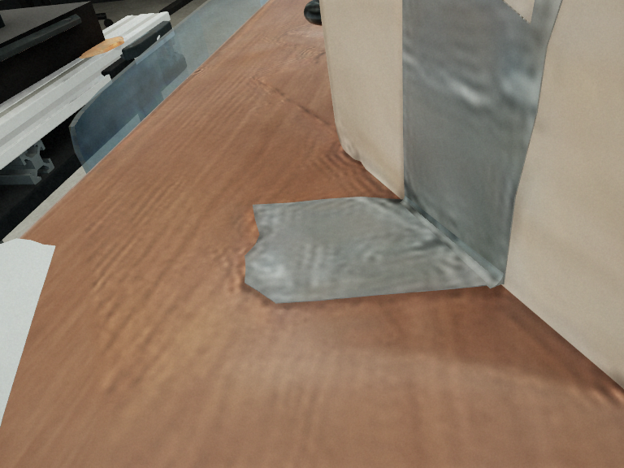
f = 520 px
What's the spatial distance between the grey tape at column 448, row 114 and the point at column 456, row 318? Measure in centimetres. 4.9
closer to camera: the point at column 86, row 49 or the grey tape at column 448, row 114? grey tape at column 448, row 114
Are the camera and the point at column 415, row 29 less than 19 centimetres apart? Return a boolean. True
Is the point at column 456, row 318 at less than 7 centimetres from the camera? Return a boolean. False
